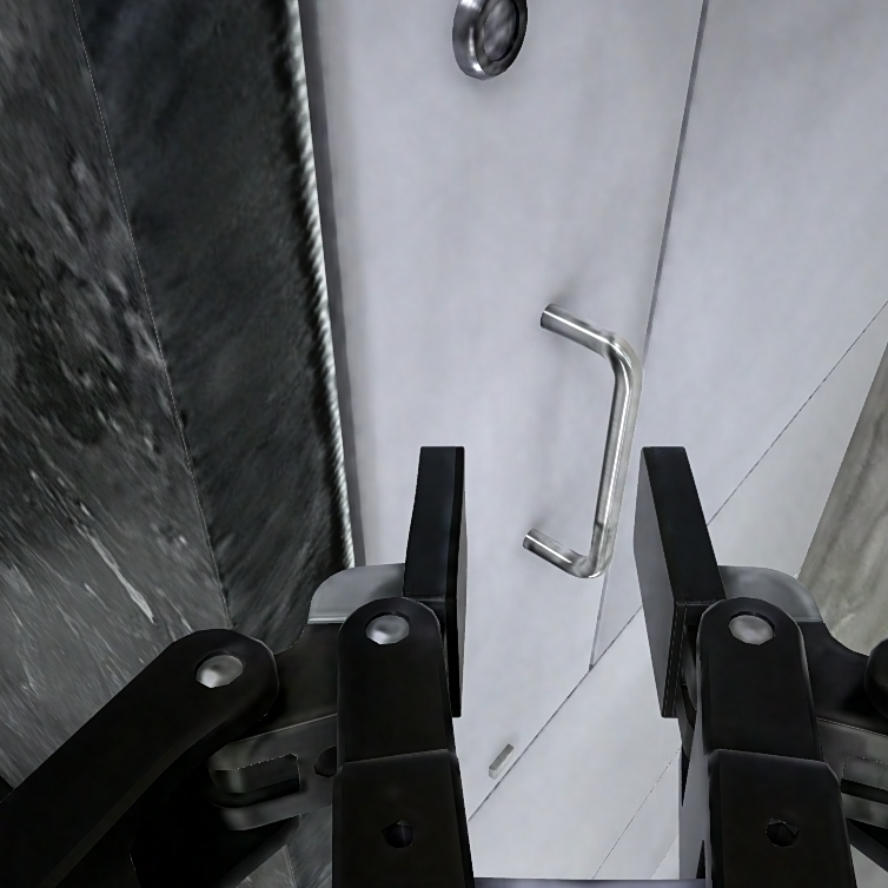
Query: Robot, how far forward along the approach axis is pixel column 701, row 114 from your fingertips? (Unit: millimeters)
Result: About 204 millimeters
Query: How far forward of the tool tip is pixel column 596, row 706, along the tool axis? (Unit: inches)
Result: About 10.6 inches
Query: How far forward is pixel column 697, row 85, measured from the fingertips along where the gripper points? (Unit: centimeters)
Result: About 19.6 centimeters
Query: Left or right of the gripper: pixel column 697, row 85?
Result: Right
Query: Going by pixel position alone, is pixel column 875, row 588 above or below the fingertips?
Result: Below
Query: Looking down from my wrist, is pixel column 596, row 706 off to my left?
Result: No
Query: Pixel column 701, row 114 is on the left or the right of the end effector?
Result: Right
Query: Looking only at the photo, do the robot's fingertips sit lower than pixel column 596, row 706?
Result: No
